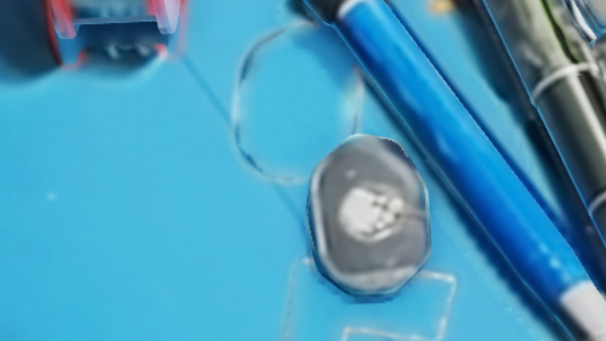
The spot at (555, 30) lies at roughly 410 millimeters from the camera.
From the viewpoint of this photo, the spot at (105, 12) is 416 millimeters away.
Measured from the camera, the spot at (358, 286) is 404 millimeters away.
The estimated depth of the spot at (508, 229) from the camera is 399 millimeters.
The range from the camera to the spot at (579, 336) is 393 millimeters.
